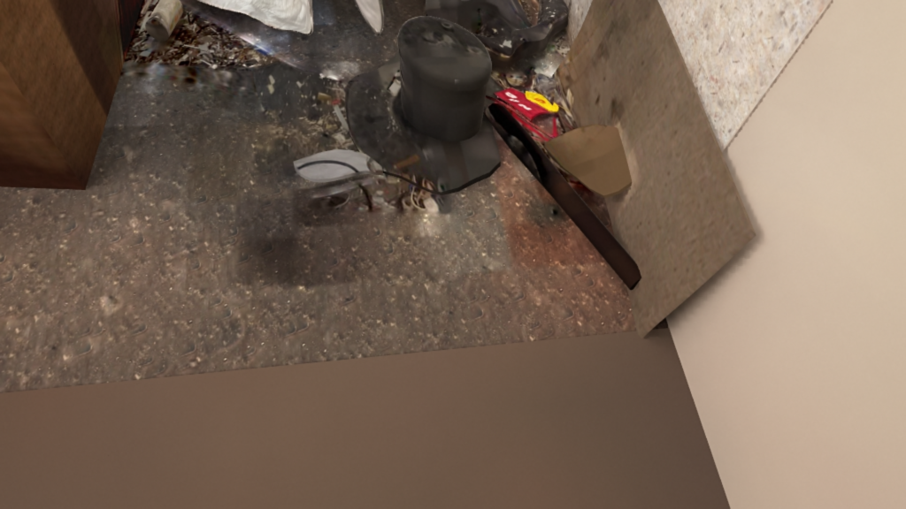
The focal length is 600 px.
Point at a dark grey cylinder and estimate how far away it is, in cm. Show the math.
Position in the image: (442, 110)
Edges: (382, 168), (489, 55)
Apparent size = √((489 − 382)² + (168 − 55)²) = 156 px
Real size ≈ 20.1 cm
Distance = focal length × real size ÷ apparent size = 600 × 20.1 ÷ 156 = 77.3 cm
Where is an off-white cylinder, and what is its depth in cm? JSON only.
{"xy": [162, 29], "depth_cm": 88.1}
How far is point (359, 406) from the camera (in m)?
0.649
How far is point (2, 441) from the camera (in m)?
0.601
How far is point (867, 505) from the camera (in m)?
0.448
